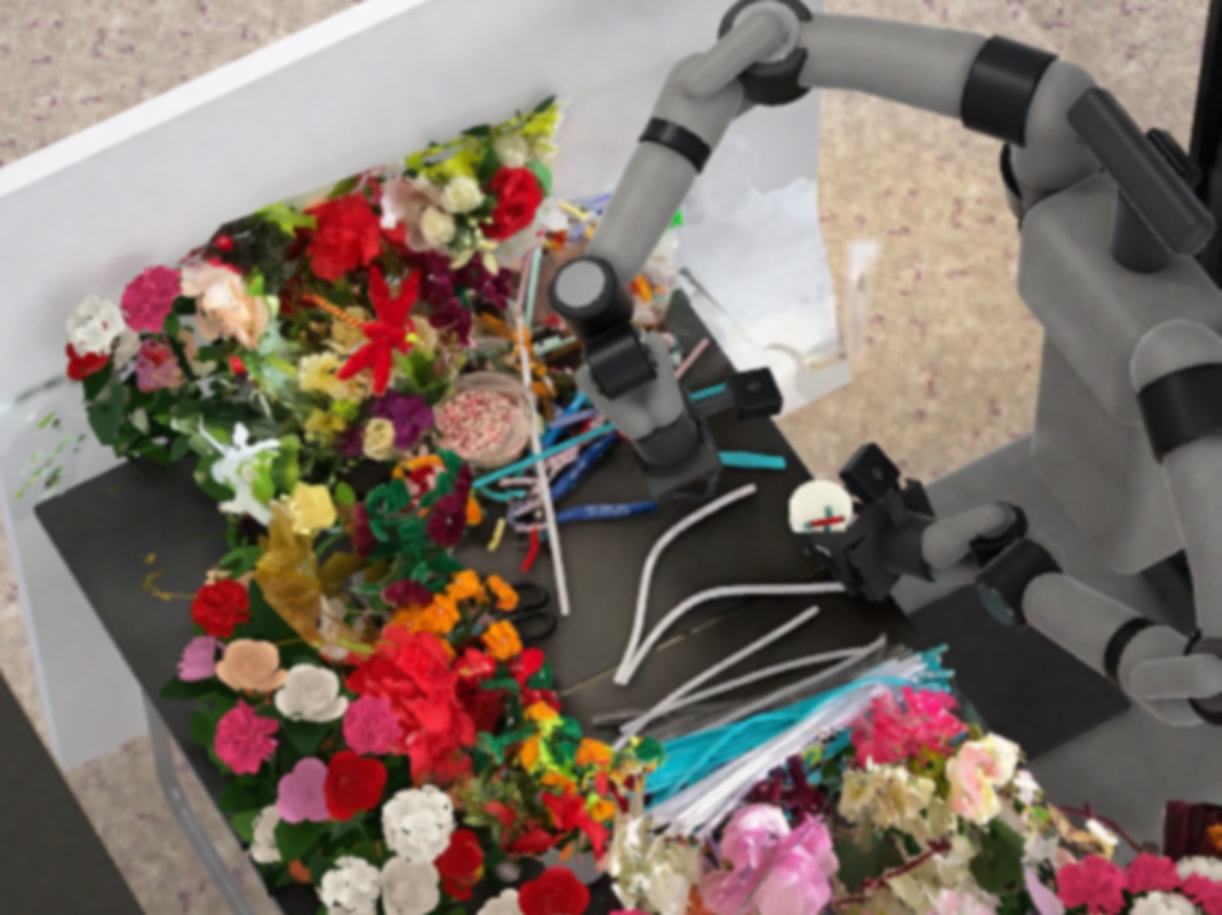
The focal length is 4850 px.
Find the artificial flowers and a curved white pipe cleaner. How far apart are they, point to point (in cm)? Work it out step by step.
Artificial flowers: pixel (262, 303), depth: about 436.6 cm
Curved white pipe cleaner: pixel (662, 542), depth: about 448.3 cm
Offset in the image plane: about 42.5 cm
Depth offset = 448.3 - 436.6 = 11.7 cm
Distance = sqrt(offset in the image plane^2 + depth offset^2) = sqrt(42.5^2 + 11.7^2) = 44.1 cm
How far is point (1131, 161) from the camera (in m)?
4.139
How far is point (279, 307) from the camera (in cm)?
447.3
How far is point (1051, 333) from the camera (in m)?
4.332
